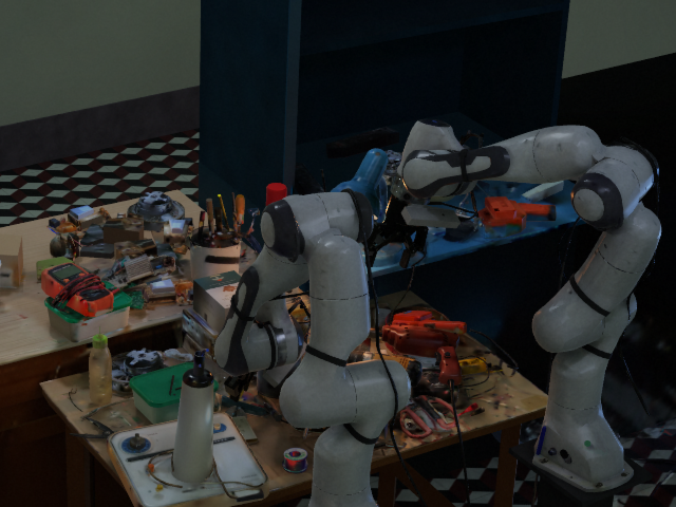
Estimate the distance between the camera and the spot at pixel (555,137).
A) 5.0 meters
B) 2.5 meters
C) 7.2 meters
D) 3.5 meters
D
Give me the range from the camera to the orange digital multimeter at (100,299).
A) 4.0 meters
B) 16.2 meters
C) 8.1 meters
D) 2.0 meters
A
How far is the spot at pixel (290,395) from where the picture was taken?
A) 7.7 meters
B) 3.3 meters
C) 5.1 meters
B
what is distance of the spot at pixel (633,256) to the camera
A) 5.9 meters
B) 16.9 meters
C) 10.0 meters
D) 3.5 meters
D
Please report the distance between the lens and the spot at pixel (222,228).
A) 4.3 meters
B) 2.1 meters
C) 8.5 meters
A
